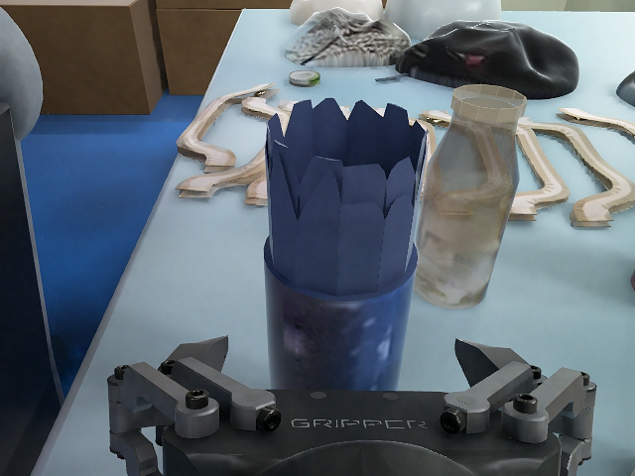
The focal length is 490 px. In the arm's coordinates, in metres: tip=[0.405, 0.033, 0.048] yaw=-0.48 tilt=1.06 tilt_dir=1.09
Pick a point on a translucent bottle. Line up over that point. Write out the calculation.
Translucent bottle: pixel (470, 221)
Where the gripper would land: (333, 437)
Gap right in the picture: about 0.093 m
Gap up in the picture: about 0.118 m
Picture right, in the arm's axes = (cos(yaw), sin(yaw)) = (cos(-0.48), sin(-0.48)) = (0.887, -0.462)
Picture up, in the arm's axes = (-sin(yaw), cos(yaw)) = (0.462, 0.887)
Move = gap right * picture right + gap up * picture up = 0.093 * (0.887, -0.462) + 0.118 * (0.462, 0.887) = (0.137, 0.062) m
Target = tip + move = (0.405, 0.033) + (0.137, 0.062) = (0.542, 0.095) m
Distance to move = sqrt(0.137^2 + 0.062^2) = 0.150 m
Lined up before the move (within 0.02 m)? 0.150 >= 0.02, so no
